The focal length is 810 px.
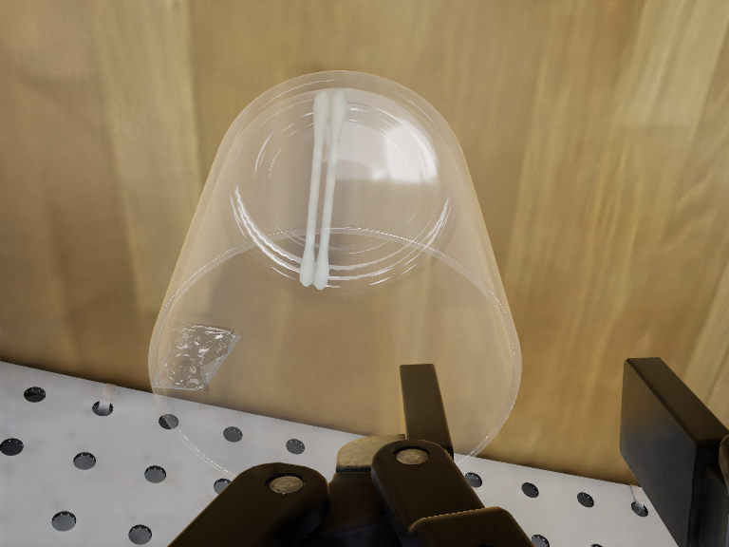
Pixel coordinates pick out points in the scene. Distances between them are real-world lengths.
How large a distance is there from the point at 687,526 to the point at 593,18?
0.160 m

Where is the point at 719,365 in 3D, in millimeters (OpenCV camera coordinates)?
(141, 36, 322)

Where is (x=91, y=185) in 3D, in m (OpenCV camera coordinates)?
(-0.091, -0.029, 0.272)

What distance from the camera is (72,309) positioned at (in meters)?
0.302

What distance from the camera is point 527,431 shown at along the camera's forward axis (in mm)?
343

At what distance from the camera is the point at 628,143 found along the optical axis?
0.868 ft

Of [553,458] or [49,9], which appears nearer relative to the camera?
[49,9]

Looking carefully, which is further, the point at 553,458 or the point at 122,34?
the point at 553,458

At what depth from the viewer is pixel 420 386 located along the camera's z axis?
0.501 ft

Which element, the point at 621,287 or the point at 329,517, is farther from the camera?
the point at 621,287

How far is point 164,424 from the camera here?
33.1 cm

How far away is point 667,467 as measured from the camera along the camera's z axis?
0.141 m

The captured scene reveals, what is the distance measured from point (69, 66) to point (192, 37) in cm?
3.9

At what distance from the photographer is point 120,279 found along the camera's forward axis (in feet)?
0.966

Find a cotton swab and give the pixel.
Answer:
[322,261]

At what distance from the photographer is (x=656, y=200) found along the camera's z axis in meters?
0.277

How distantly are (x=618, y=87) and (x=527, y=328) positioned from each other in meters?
0.098
